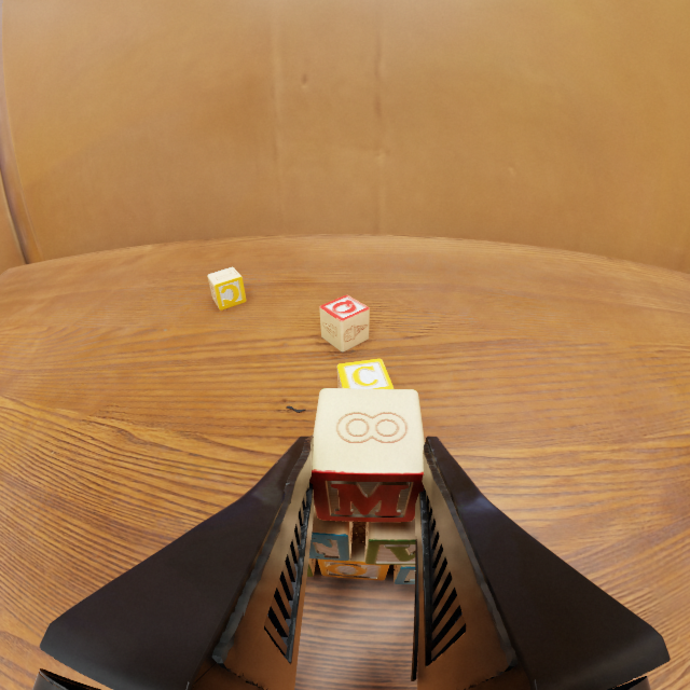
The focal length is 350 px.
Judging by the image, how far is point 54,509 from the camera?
0.150 metres

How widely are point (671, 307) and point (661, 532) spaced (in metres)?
0.381

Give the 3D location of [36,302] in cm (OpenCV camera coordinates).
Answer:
(-47.6, -6.6, 38.5)

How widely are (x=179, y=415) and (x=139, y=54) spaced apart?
1.807 feet

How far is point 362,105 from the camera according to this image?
0.387m

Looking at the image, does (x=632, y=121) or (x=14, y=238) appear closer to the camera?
(x=632, y=121)

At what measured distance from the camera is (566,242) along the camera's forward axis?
0.470m

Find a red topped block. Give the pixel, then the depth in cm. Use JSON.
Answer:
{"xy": [342, 334], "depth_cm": 26.4}

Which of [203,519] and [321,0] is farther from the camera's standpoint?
[321,0]

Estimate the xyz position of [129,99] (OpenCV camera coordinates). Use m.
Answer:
(-0.345, -0.394, 0.385)

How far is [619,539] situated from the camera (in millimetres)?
132

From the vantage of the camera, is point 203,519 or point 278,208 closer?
point 203,519

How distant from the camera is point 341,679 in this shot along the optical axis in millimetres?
98

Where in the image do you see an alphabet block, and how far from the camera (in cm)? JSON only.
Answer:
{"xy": [353, 463], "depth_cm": 8.2}

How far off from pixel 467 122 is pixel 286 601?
51.5 centimetres

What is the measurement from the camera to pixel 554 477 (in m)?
0.174

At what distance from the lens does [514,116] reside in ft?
1.210

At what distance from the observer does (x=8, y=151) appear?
0.442 m

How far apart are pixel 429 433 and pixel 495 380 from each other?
0.076m
